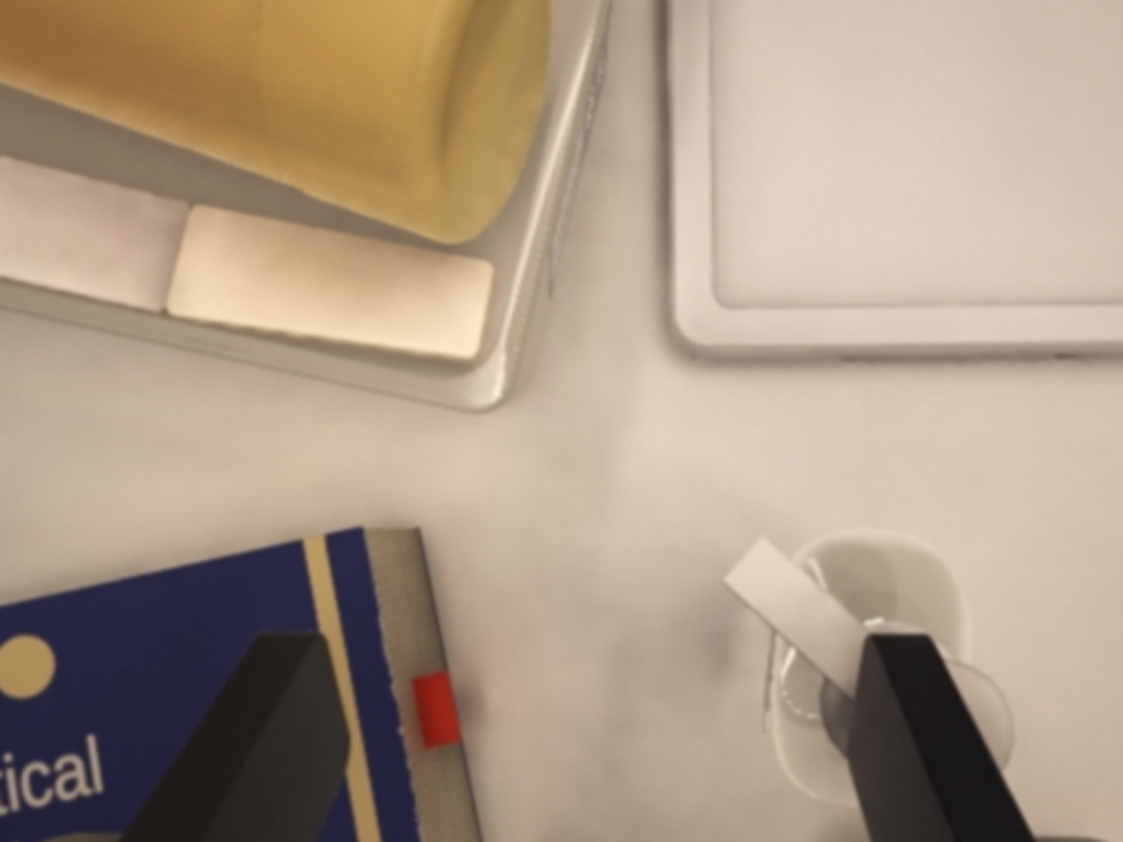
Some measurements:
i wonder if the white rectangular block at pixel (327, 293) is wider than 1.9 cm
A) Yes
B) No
A
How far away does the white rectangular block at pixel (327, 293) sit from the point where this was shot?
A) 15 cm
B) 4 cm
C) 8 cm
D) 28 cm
D
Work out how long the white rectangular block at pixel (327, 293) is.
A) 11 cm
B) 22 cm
A
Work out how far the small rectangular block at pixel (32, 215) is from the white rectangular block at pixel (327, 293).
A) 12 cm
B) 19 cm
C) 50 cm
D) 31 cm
A
